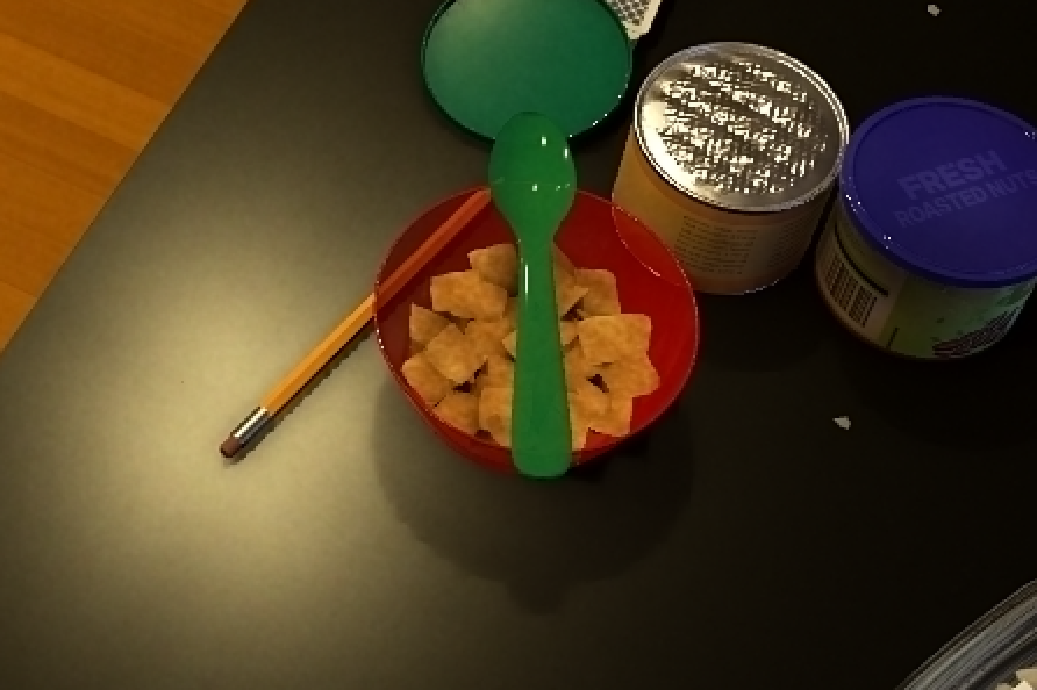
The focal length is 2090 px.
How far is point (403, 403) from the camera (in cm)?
82.4
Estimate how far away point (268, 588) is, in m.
0.781
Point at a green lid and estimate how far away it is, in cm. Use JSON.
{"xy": [498, 38], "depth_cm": 90.8}
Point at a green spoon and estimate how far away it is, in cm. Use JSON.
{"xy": [542, 191], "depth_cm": 81.6}
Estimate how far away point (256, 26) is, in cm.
92.8
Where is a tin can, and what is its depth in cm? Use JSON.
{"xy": [682, 219], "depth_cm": 81.7}
